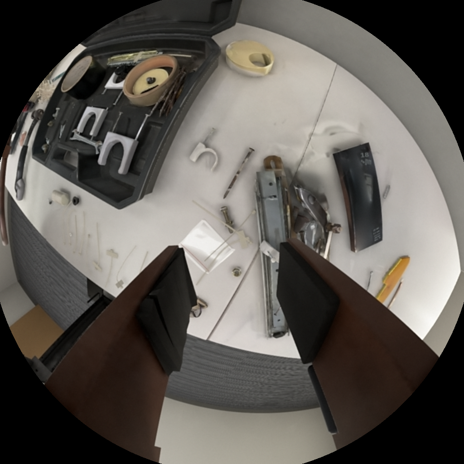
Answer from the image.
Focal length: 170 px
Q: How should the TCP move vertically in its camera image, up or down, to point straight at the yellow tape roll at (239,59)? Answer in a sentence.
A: Nudge it up.
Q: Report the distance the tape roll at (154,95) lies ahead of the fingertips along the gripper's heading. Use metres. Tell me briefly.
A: About 0.145 metres along the axis.
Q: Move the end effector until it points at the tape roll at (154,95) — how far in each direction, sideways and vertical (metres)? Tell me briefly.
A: About 0.100 metres left and 0.164 metres up.
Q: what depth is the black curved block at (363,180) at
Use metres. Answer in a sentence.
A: Its depth is about 0.191 metres.
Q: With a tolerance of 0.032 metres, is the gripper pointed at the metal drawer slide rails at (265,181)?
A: no
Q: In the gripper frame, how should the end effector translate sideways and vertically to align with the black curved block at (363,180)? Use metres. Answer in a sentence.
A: Move 0.203 metres right and 0.056 metres up.
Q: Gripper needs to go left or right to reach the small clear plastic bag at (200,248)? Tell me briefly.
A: Left, no doubt.
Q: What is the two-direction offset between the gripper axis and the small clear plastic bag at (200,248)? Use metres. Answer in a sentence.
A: Shift 0.040 metres left and 0.052 metres down.
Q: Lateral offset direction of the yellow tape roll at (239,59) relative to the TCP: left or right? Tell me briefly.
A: From what I can see, right.
